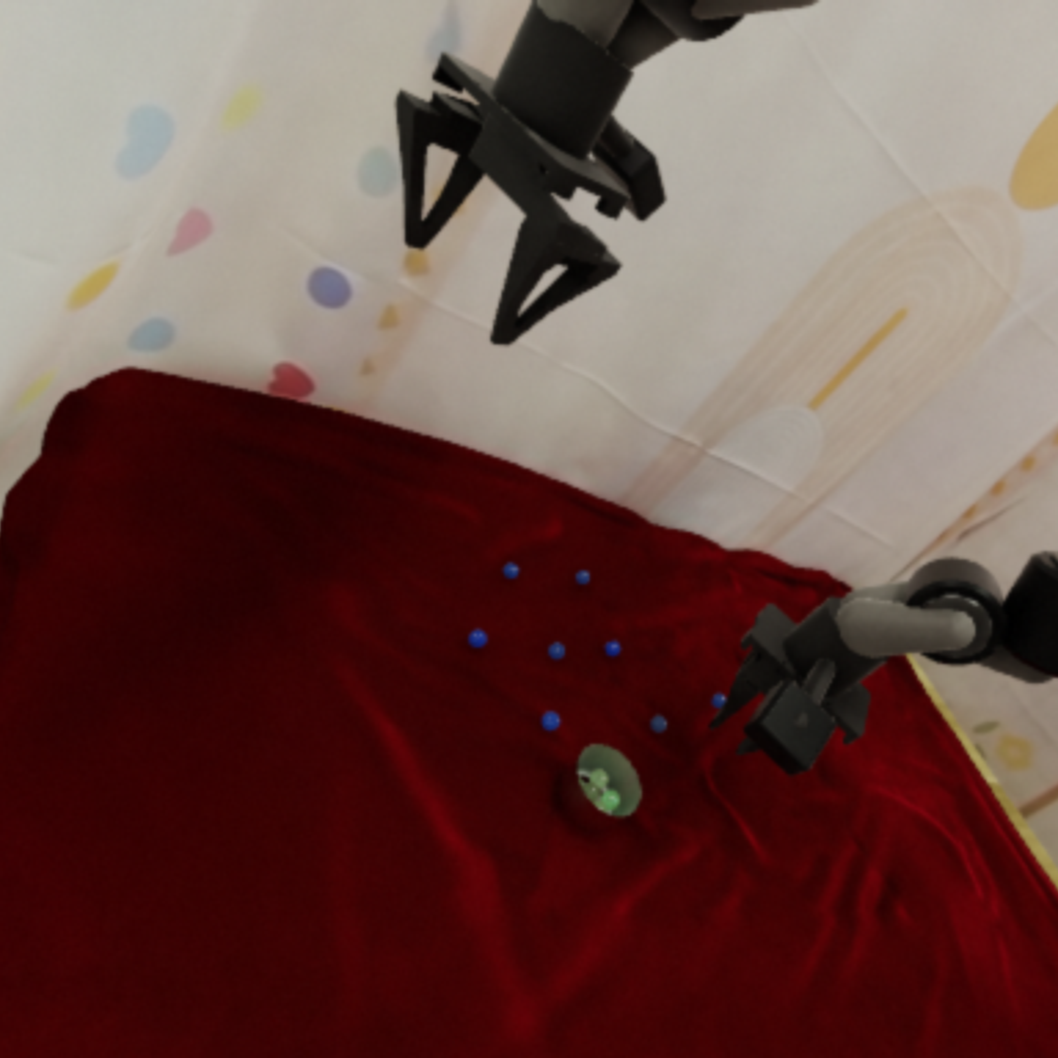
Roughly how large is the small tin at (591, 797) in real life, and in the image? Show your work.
Actual size: about 5.7 cm
Opposite edges: (571, 818), (627, 762)
Size in pixels = sqrt((627 - 571)^2 + (818 - 762)^2) = 79 px
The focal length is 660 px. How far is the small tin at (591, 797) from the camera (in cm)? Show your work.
Distance from the camera = focal length * actual size / size in pixels = 660 * 5.7 / 79 = 47.6 cm
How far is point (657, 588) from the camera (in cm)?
72.0
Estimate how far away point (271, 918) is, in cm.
32.0
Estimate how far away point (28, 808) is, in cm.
29.7
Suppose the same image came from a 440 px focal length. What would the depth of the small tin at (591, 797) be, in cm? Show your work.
Distance from the camera = focal length * actual size / size in pixels = 440 * 5.7 / 79 = 31.7 cm
